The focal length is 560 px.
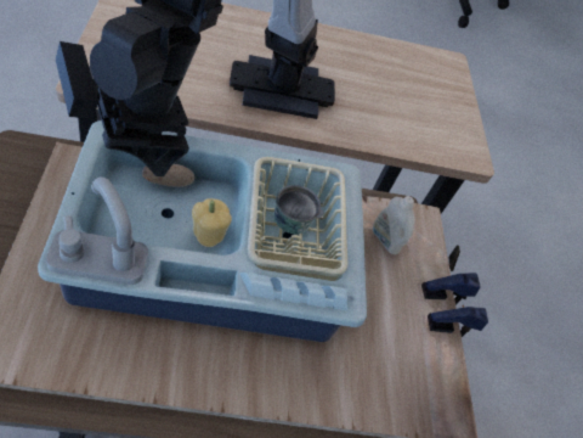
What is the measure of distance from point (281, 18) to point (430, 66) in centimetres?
46.6

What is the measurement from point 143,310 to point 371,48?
80.0cm

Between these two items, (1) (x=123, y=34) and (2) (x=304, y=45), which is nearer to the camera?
(1) (x=123, y=34)

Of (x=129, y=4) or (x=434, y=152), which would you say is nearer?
(x=434, y=152)

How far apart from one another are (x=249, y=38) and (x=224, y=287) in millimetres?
635

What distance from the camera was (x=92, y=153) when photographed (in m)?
0.740

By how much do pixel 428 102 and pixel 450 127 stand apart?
72mm

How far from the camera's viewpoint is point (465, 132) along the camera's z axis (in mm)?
1107

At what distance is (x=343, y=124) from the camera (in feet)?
3.418

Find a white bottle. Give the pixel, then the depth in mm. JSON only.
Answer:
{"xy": [392, 226], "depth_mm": 826}

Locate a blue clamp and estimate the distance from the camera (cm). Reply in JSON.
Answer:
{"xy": [475, 316], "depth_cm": 76.6}

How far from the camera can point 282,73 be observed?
1004mm

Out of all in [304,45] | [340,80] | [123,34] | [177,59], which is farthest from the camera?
[340,80]

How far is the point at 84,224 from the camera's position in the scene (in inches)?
27.82

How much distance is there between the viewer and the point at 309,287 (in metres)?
0.667

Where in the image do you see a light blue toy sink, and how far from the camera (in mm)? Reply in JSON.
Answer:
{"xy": [135, 222], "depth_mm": 756}

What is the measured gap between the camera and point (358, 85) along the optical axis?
1125 mm

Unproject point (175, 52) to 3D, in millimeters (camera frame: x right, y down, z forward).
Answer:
(-119, -171, 570)

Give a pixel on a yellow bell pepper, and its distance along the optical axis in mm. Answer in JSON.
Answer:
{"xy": [204, 213], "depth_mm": 722}

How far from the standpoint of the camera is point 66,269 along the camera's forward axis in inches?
24.25

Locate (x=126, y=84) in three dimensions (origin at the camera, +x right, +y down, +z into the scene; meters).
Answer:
(-0.157, -0.128, 0.524)

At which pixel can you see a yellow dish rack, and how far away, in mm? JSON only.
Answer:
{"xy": [276, 260], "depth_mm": 693}
